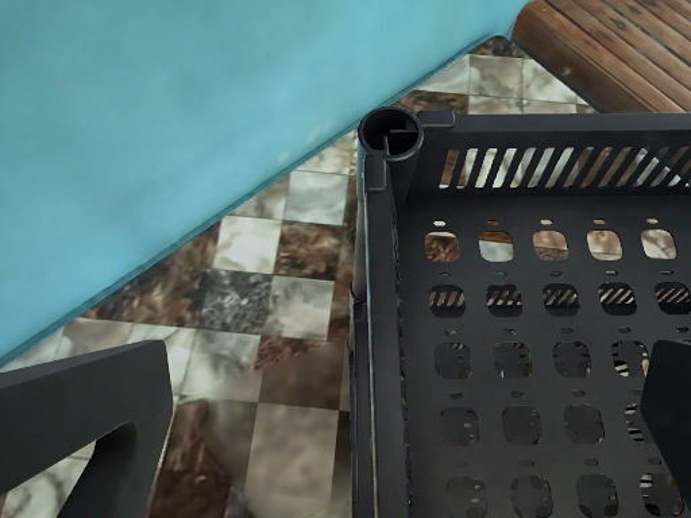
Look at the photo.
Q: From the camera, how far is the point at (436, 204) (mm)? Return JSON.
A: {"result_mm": 189}
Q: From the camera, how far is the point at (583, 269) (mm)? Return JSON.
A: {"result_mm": 179}
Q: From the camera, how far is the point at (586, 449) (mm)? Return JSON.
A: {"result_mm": 157}
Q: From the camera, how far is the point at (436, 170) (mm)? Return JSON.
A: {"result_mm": 177}
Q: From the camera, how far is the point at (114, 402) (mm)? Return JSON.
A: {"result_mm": 65}
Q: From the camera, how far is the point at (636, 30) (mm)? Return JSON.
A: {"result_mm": 663}
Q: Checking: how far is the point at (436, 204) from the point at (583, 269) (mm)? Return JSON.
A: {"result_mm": 57}
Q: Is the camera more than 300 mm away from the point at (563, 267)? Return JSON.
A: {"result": false}
